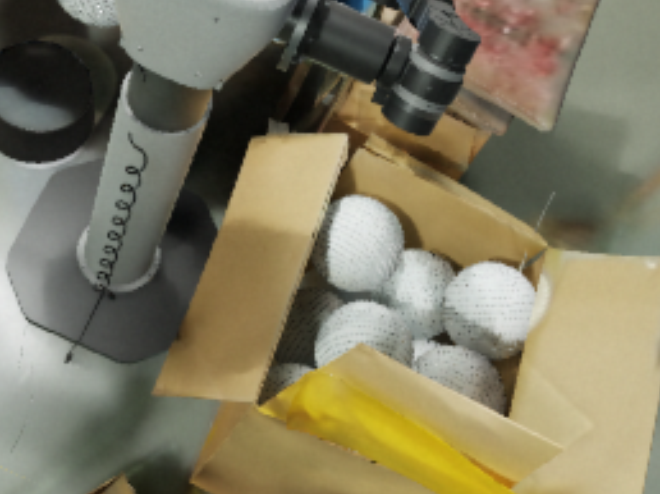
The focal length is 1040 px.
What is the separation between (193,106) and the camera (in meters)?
1.890

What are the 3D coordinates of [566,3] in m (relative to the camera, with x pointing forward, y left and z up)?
(2.419, -0.546, 0.564)

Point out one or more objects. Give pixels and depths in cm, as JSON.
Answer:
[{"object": "dark cylinder", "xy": [39, 111], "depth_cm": 266.3}]

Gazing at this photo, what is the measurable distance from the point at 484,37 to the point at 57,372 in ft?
4.261

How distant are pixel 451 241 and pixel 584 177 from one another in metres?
1.068

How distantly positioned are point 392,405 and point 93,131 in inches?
54.70

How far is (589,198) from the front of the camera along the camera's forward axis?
326.0 cm

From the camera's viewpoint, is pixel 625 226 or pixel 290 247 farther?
pixel 625 226

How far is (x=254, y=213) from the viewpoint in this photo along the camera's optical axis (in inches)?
87.35

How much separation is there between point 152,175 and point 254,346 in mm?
406

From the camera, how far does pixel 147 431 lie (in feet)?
8.446

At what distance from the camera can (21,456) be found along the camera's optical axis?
246.0cm

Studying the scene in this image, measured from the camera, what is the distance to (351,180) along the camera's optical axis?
2.316m

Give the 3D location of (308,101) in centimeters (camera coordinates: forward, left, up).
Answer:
(309.8, 6.5, 43.7)

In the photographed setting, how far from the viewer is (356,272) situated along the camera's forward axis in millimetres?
2218

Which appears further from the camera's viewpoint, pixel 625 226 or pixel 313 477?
pixel 625 226

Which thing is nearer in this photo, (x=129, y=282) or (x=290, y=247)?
(x=290, y=247)

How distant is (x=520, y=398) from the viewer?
2.059 meters
